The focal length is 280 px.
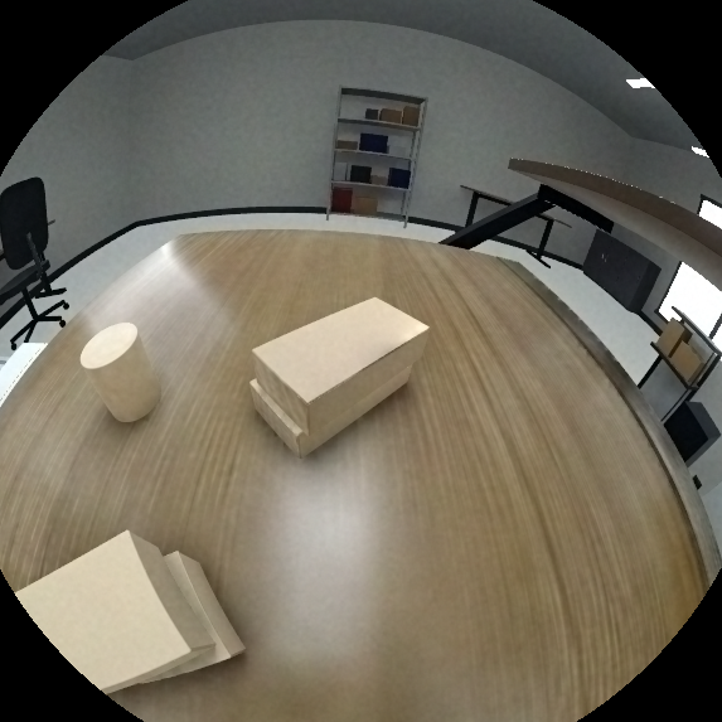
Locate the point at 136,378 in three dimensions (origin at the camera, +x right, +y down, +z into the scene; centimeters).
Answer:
(-8.6, 0.6, 8.4)

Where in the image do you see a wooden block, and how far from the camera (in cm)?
(136, 599), 2.7 cm

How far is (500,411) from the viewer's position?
0.12 meters

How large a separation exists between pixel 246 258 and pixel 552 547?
0.904 ft

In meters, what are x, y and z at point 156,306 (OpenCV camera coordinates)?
(-0.138, -0.038, 0.155)

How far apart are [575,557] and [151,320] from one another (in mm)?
245

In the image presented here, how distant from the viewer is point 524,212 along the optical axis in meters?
0.29

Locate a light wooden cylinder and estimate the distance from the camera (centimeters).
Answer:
[117, 350], 7.6 centimeters

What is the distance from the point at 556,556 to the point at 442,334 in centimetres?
12.8

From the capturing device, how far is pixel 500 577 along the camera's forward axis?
6.2 cm

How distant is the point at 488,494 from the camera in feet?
0.28

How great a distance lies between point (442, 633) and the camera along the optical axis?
0.05m

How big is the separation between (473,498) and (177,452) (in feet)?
0.35

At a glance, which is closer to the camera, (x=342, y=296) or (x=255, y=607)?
(x=255, y=607)

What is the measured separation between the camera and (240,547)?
64 millimetres

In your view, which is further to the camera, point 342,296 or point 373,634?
point 342,296

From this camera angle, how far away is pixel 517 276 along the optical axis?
0.913 feet

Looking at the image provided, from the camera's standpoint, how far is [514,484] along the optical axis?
89 mm

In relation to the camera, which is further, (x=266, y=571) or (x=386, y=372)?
(x=386, y=372)
